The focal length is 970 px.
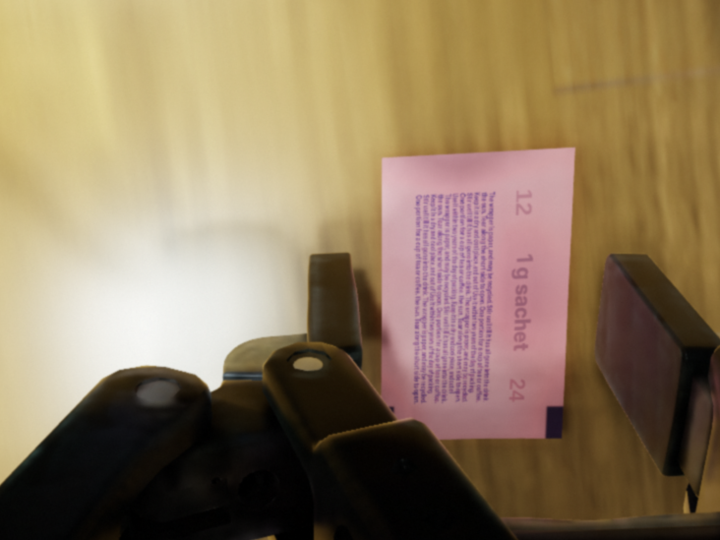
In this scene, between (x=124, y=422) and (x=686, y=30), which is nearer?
(x=124, y=422)

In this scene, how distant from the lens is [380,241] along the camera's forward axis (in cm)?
17.7

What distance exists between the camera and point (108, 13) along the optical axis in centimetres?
16.8

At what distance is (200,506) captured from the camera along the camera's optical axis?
11.8 centimetres

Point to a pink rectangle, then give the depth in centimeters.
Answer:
(502,230), 17.5 centimeters

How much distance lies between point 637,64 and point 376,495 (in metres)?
0.113

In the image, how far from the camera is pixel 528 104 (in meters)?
0.174

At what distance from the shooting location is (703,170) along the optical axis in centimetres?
17.8

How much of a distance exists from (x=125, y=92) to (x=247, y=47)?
2.3 cm

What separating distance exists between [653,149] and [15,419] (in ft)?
0.418

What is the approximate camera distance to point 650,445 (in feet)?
0.484

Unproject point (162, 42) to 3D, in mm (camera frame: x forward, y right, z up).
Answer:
(169, -35, 40)

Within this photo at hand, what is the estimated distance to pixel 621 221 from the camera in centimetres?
17.9

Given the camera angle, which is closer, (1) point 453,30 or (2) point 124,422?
(2) point 124,422

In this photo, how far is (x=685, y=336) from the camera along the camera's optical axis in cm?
13.8

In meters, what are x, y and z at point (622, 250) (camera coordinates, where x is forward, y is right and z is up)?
(0.179, 0.049, 0.004)

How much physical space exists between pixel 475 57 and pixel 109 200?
70 mm
